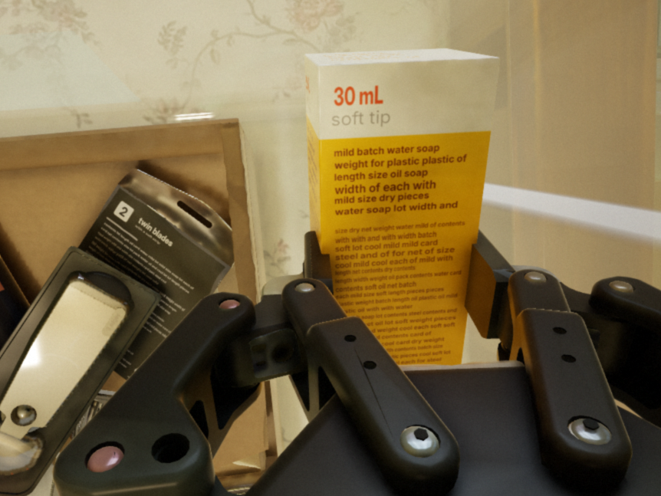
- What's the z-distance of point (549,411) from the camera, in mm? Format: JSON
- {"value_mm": 79}
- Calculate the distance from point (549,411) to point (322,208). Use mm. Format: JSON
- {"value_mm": 80}
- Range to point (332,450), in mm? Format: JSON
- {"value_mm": 80}
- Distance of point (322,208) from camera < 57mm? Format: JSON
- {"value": false}
